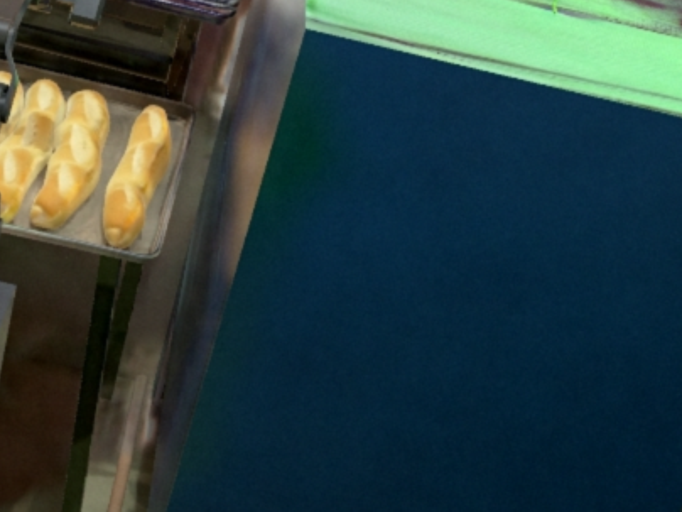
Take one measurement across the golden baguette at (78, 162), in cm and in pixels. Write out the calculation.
Actual span ≈ 7.9 cm
Edge pixels: (52, 154), (101, 169)
Span in pixels = sqrt((101 - 52)^2 + (169 - 154)^2) = 51 px
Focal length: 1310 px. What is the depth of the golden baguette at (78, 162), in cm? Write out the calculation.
Depth = focal length * actual span / span in pixels = 1310 * 7.9 / 51 = 202.9 cm
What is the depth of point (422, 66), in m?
1.54
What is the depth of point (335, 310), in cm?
173.4
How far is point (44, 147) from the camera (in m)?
2.09
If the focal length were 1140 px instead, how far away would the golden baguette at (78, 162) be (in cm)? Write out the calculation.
Depth = focal length * actual span / span in pixels = 1140 * 7.9 / 51 = 176.6 cm
